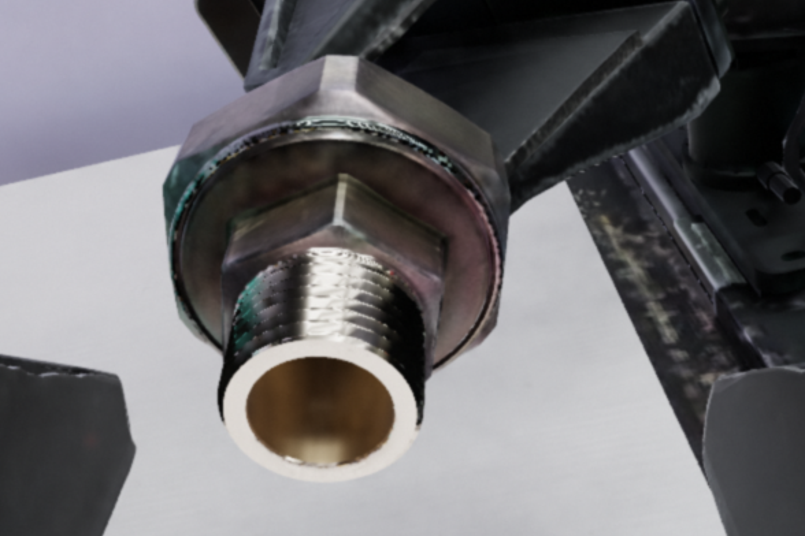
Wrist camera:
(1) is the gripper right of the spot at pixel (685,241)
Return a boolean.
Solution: False
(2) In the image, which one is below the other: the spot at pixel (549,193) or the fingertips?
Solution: The fingertips
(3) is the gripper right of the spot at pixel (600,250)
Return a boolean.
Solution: False
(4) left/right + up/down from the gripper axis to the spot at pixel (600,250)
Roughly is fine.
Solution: Right: 4 in, then down: 7 in
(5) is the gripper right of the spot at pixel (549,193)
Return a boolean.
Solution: False
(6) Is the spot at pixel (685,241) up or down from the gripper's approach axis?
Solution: Down
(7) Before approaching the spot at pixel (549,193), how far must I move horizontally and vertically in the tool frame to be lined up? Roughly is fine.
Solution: Right: 3 in, then down: 7 in
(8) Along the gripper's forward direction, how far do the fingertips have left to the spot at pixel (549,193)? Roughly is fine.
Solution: 15 in
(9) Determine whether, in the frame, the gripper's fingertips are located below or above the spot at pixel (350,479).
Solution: Above
